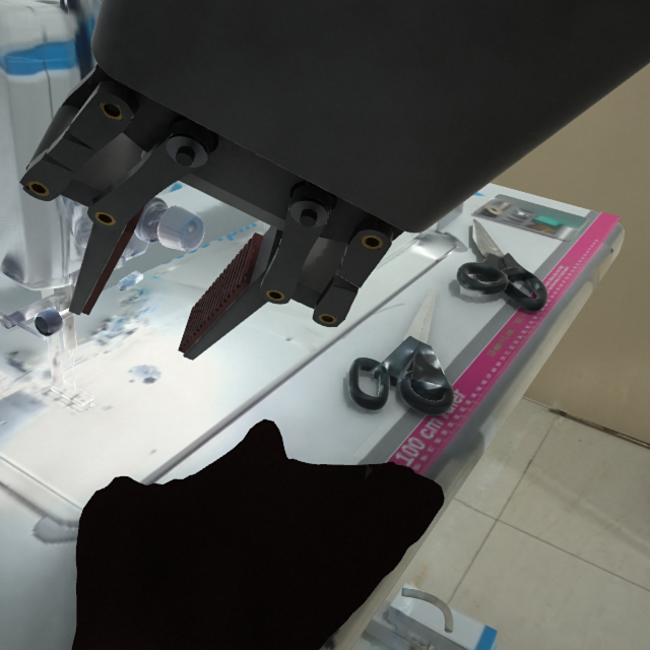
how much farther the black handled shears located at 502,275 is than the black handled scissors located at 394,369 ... 5.2 inches
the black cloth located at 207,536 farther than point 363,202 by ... 5.8 inches
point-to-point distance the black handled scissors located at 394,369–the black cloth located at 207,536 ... 7.7 inches
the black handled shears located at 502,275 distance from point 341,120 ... 18.9 inches
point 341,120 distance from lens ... 5.8 inches
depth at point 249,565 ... 11.9 inches
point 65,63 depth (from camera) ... 12.1 inches
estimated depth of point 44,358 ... 18.0 inches
